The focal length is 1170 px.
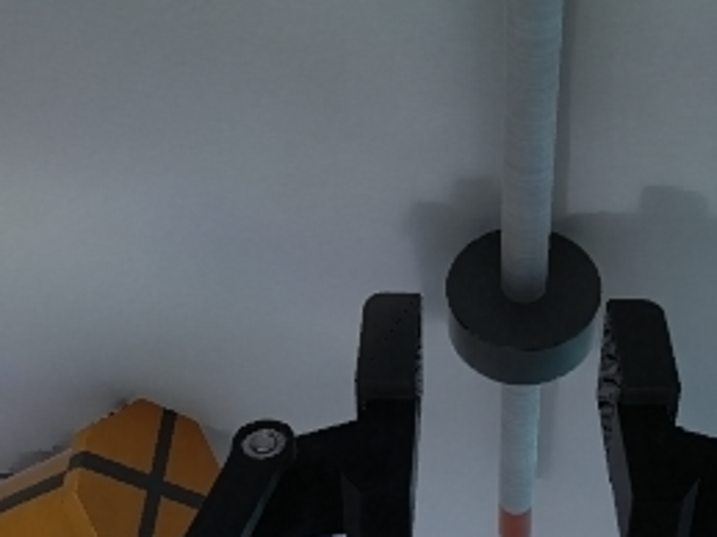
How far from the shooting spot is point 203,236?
0.229 m

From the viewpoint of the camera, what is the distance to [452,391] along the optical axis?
27.5 centimetres

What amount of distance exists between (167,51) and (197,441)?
0.437 ft

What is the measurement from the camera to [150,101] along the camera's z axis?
19.6 cm

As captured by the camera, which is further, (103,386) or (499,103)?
(103,386)

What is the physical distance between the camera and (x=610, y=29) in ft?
0.563

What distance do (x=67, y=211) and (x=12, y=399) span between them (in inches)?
3.41

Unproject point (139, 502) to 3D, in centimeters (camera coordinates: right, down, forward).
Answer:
(-4.9, 5.3, 27.7)

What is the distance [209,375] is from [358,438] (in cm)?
13.5

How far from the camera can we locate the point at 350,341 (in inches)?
10.19

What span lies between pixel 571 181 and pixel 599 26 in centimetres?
3.9

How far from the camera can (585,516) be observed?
0.334m

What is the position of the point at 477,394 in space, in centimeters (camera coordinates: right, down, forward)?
(2.8, 3.0, 27.6)

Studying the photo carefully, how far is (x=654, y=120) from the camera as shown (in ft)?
0.617

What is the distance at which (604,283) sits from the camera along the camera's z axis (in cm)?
23.1
